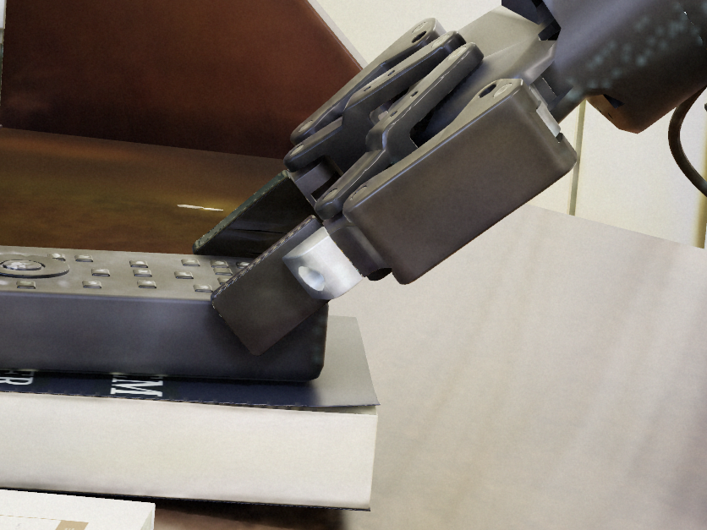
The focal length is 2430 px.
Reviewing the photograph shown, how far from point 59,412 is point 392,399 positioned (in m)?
0.190

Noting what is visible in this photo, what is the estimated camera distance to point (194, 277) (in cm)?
69.8

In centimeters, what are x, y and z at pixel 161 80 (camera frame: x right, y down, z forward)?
(-9.8, -9.4, 123.5)

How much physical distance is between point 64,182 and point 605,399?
1.109 feet

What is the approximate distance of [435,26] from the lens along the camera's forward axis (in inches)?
29.49

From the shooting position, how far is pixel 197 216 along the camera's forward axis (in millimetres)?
1069

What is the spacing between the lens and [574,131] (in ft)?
5.407

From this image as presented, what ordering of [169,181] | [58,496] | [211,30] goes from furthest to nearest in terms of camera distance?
[211,30] → [169,181] → [58,496]

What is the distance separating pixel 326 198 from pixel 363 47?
101.3 cm

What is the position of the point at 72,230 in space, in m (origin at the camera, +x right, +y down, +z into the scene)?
(-0.118, -0.015, 1.019)

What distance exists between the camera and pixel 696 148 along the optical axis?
5.364 feet

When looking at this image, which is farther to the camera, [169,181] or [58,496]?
[169,181]

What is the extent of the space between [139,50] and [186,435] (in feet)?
1.944

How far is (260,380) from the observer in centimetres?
68.8

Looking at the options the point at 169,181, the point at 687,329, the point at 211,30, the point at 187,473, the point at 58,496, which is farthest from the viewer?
the point at 211,30

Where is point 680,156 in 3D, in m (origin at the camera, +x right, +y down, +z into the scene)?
(0.118, -0.039, 0.874)

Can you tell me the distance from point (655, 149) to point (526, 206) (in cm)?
45.8

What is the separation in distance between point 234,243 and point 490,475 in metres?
0.115

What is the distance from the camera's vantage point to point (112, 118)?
1.244m

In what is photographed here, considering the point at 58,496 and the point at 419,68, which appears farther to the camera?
the point at 419,68

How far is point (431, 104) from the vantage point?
0.674 metres

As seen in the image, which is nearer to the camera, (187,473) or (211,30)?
(187,473)

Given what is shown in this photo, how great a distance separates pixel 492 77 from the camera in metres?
0.666
